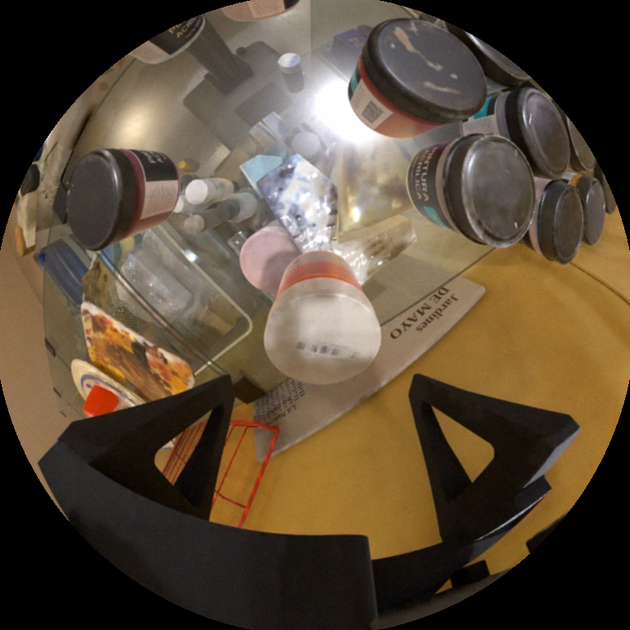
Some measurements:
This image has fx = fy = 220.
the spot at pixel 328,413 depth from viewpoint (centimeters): 19.7
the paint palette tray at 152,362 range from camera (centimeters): 22.6
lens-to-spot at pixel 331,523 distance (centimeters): 11.4
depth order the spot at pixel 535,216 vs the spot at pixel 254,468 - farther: spot at pixel 254,468
